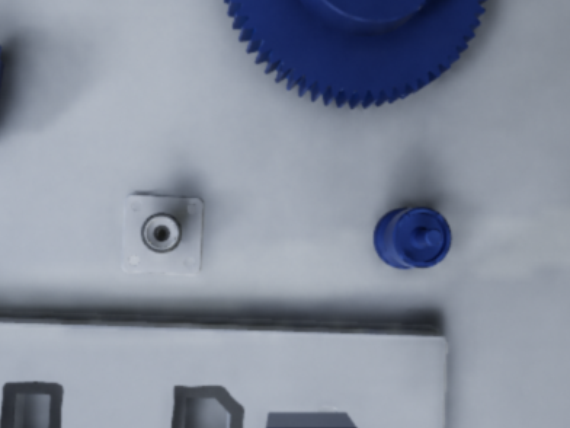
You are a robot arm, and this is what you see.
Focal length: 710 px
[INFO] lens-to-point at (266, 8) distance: 16.0 cm.
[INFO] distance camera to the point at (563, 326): 17.7 cm.
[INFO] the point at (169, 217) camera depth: 14.8 cm.
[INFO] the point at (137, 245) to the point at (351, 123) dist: 5.8 cm.
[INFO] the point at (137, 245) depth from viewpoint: 16.1 cm.
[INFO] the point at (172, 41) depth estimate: 16.6 cm.
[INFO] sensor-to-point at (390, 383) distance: 16.1 cm.
